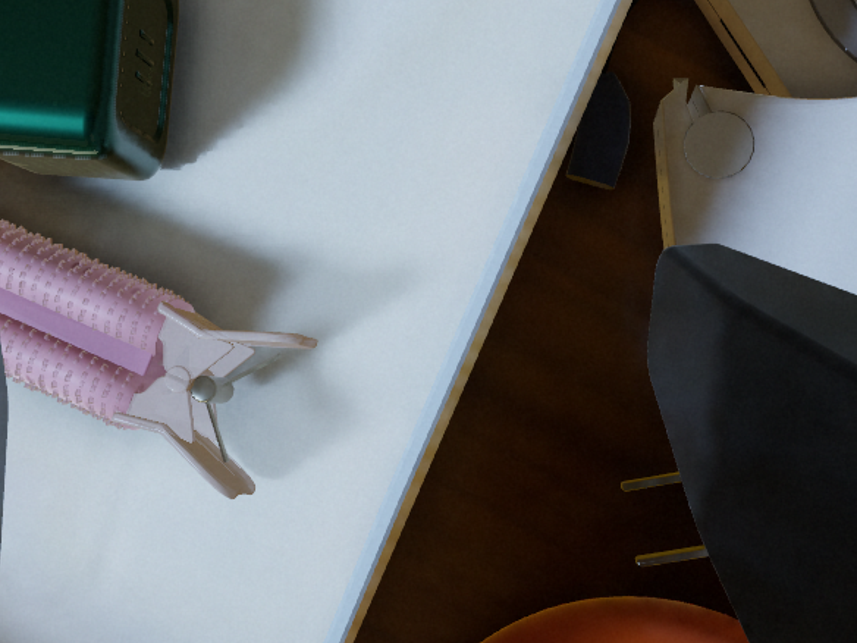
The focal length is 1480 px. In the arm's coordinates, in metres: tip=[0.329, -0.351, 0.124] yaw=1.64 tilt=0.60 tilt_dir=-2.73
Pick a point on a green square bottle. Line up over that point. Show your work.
Green square bottle: at (106, 90)
Spot straight below the gripper: (456, 378)
Offset right in the picture ≈ -0.051 m
Offset up in the picture ≈ 0.049 m
Picture right, in the arm's axes = (cos(yaw), sin(yaw)) = (cos(1.64), sin(1.64)) = (-0.069, 0.998)
Picture up, in the arm's axes = (-sin(yaw), cos(yaw)) = (-0.998, -0.069)
Move = offset right * picture right + offset up * picture up = -0.051 * (-0.069, 0.998) + 0.049 * (-0.998, -0.069) = (-0.045, -0.054) m
Goal = tip + move = (0.329, -0.351) + (-0.045, -0.054) = (0.284, -0.405) m
Length of the move = sqrt((-0.045)^2 + (-0.054)^2) = 0.070 m
Lined up to begin with (within 0.02 m)? 0.070 >= 0.02, so no
